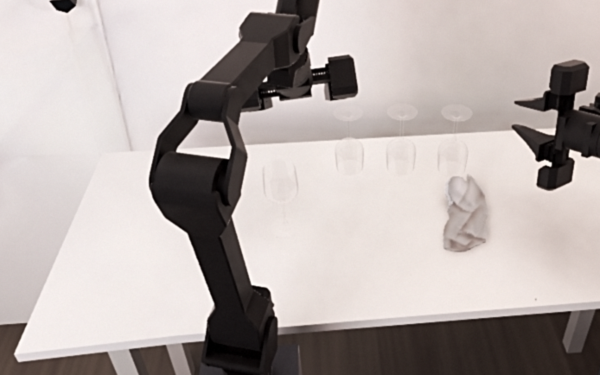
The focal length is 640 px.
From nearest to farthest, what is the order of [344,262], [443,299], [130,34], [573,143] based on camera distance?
[573,143]
[443,299]
[344,262]
[130,34]

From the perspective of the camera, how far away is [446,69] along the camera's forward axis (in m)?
1.444

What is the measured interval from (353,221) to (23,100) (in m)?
0.835

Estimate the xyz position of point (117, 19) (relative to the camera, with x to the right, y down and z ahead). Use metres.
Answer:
(-0.378, -0.350, 1.373)

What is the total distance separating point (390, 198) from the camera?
117.8 centimetres

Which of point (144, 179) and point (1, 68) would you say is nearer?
point (144, 179)

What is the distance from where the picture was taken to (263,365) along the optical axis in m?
0.801

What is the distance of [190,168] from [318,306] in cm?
44.4

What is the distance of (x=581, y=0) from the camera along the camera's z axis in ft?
4.392

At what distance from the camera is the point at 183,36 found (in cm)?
139.7

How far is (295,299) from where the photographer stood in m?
1.005

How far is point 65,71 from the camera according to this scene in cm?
144.6

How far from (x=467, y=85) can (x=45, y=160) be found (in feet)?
3.356

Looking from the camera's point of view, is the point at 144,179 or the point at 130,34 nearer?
the point at 144,179

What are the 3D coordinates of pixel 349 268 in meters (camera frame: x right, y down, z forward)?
(0.083, 0.133, 1.048)

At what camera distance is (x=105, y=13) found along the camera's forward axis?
1365mm

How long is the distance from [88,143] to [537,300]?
109.2 centimetres

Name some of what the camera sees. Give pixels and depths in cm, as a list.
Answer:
- grey cloth (470, 225): 109.2 cm
- clear wine glass (348, 164): 121.8 cm
